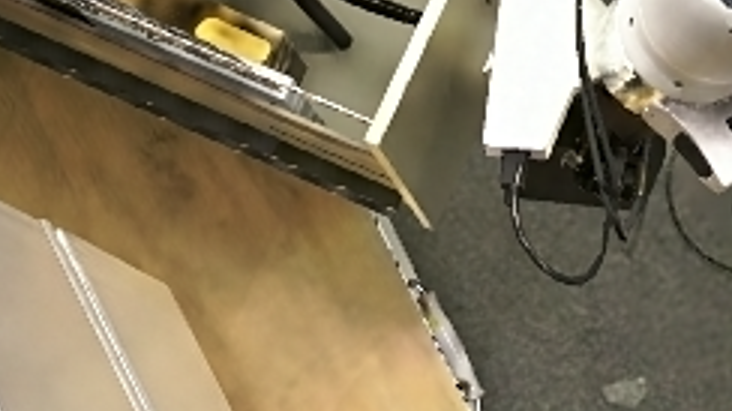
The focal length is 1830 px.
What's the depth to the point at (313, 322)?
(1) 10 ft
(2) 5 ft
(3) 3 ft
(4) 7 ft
2
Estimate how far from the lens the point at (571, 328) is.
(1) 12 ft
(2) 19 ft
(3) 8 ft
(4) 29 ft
3
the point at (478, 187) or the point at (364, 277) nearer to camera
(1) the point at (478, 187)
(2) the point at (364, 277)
2
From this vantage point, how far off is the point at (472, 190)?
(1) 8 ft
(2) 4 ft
1
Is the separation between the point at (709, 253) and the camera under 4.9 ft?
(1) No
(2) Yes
1
